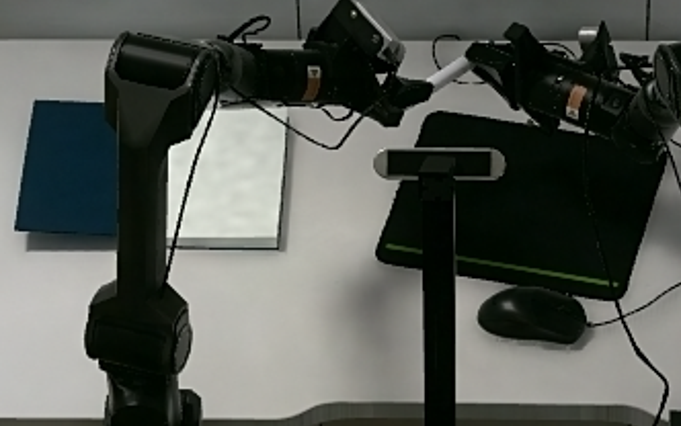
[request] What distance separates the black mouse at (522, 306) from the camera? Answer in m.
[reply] 3.87 m.
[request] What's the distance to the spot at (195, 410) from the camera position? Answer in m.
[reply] 3.76 m.
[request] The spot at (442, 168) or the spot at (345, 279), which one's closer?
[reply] The spot at (442, 168).
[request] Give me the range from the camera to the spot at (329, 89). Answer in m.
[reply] 3.83 m.
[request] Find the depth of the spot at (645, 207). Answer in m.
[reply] 4.02 m.
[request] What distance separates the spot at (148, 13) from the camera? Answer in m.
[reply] 4.23 m.
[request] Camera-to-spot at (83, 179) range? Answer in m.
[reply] 4.04 m.
